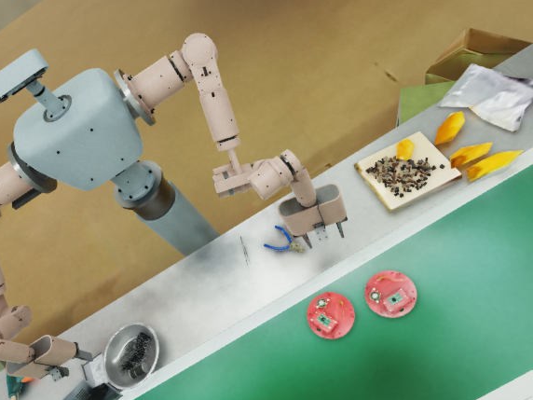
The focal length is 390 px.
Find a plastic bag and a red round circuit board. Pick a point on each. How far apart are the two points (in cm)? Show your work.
Plastic bag: at (498, 108), depth ≈ 113.4 cm
Red round circuit board: at (381, 286), depth ≈ 104.5 cm
Gap in the image plane ≈ 62.1 cm
Depth gap = 113.4 − 104.5 = 8.9 cm
Straight-line distance = √(gap in the image plane² + depth gap²) = √(62.1² + 8.9²) = 62.7 cm
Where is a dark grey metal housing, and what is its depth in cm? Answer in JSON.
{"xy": [84, 399], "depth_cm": 119.7}
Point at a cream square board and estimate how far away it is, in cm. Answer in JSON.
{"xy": [390, 202], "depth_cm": 112.5}
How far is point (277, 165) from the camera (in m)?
0.791
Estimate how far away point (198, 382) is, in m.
1.114
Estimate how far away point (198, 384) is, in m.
1.112
